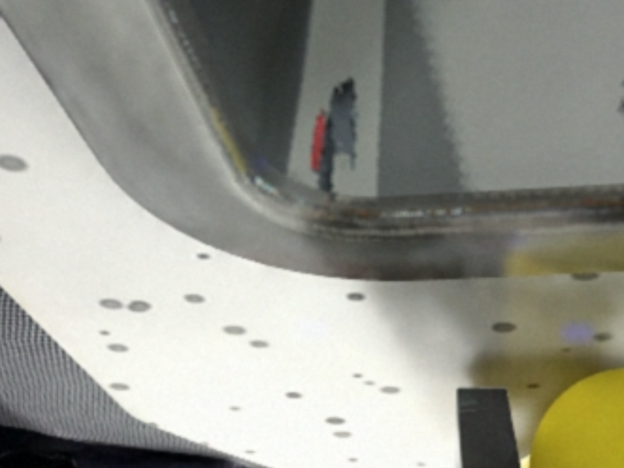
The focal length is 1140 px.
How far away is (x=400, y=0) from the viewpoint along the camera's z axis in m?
0.135

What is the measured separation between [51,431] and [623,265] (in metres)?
0.418

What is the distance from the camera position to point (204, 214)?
123mm

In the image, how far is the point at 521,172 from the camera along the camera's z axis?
0.122 metres

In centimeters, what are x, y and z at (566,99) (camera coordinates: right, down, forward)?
(2.8, -1.5, 12.4)

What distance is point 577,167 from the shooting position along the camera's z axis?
12.1 cm

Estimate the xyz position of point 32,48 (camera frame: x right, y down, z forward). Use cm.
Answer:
(-2.4, -1.6, 10.2)

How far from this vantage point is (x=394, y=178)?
0.125 m

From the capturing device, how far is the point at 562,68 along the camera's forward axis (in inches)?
4.96

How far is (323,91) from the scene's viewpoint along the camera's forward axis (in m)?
0.129

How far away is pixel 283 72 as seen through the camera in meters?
0.125

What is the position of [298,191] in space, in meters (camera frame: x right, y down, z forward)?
(-0.001, -0.005, 0.123)

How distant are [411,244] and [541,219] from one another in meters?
0.015

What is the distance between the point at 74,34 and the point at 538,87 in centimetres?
5.2

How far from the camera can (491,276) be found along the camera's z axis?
0.133m
